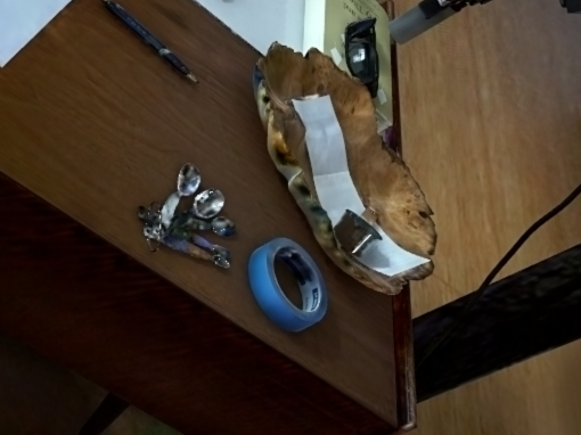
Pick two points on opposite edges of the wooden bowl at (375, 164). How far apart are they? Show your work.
Real size ~ 31.0 cm
Opposite edges: (276, 41), (405, 284)
Apparent size = sqrt((405 - 276)**2 + (284 - 41)**2) = 275 px
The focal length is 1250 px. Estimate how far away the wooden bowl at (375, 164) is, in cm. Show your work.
Distance from the camera = focal length * real size / apparent size = 1250 * 31.0 / 275 = 140.9 cm
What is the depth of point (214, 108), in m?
1.360
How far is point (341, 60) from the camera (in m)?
1.546
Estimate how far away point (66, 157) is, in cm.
114.8
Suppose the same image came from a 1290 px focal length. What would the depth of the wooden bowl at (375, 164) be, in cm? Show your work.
Distance from the camera = focal length * real size / apparent size = 1290 * 31.0 / 275 = 145.4 cm
